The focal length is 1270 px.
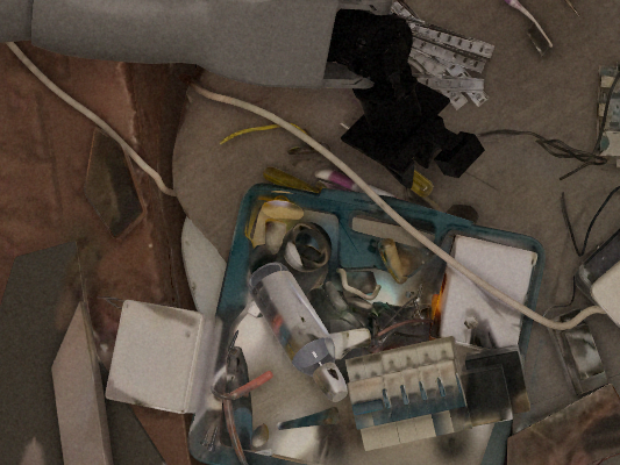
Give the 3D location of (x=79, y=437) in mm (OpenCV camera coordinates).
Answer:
(-257, 229, 1412)

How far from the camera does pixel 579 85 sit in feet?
4.63

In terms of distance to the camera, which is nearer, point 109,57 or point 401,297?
point 109,57

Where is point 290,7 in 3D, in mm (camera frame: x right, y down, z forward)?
(-18, -206, 1161)

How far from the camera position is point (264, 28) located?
116.7 centimetres

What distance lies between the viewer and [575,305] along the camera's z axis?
1.39 metres

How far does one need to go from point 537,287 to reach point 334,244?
0.23 meters

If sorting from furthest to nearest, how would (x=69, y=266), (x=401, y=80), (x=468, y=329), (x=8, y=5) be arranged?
(x=69, y=266), (x=468, y=329), (x=401, y=80), (x=8, y=5)

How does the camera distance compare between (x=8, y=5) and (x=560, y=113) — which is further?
(x=560, y=113)

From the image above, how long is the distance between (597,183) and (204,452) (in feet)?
1.72

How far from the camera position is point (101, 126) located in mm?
1476

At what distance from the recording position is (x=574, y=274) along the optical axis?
139.1cm

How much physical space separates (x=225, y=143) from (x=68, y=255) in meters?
0.22

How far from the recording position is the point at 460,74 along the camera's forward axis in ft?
4.70

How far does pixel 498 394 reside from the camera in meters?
1.29

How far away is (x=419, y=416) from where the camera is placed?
1303 mm

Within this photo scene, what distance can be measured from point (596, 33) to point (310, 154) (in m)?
0.35

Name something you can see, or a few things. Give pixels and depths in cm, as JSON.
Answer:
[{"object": "white cable", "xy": [490, 287], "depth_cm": 133.3}, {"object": "slotted metal strip", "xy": [430, 83], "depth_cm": 143.4}, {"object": "white breaker block", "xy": [412, 387], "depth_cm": 128.5}]
